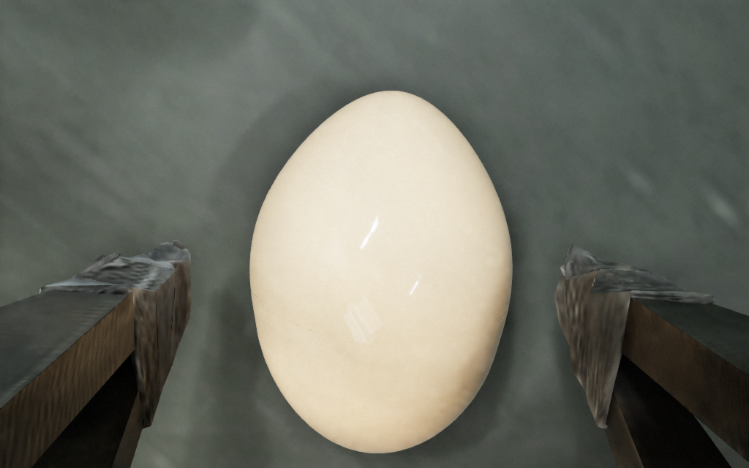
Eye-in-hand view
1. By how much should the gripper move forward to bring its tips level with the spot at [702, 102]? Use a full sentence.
Moving straight along its axis, the tool tip reaches the level of the spot at [702, 102] after 3.0cm.
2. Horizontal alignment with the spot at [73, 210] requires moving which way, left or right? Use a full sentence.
The side of the gripper that the spot at [73, 210] is on is the left.
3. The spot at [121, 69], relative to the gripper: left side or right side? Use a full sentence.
Relative to the end effector, the spot at [121, 69] falls on the left.
